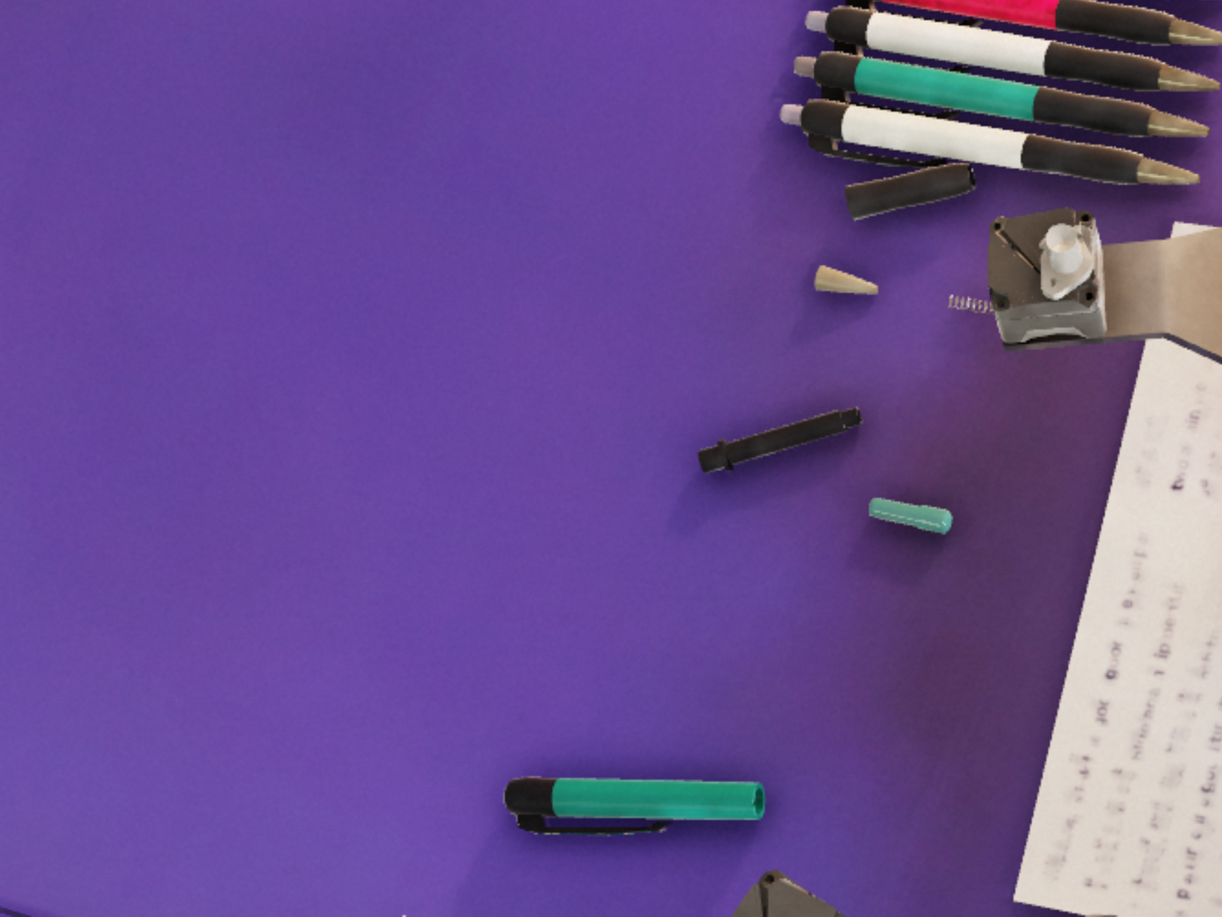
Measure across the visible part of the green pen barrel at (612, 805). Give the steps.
Real span ≈ 7.9 cm
Edge pixels: (504, 805), (764, 805)
Span in the image = 764 - 504 = 260 px
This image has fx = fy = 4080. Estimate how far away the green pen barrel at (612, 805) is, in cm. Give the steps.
Depth = focal length * real span / span in the image = 4080 * 7.9 / 260 = 124.0 cm
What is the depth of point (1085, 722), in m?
1.173
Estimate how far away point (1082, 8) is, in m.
1.265
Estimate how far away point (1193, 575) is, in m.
1.181
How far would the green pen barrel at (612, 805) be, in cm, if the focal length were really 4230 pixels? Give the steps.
Depth = focal length * real span / span in the image = 4230 * 7.9 / 260 = 128.5 cm
